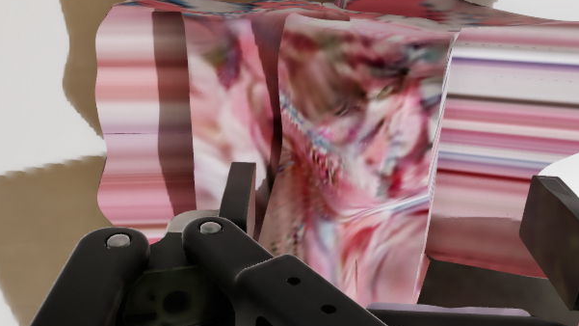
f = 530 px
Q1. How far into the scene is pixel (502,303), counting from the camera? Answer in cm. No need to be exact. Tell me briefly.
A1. 27 cm.

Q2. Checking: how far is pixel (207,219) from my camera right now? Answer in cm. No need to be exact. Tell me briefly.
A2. It's 12 cm away.

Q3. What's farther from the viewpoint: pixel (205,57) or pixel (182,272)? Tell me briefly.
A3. Pixel (205,57) is further away.

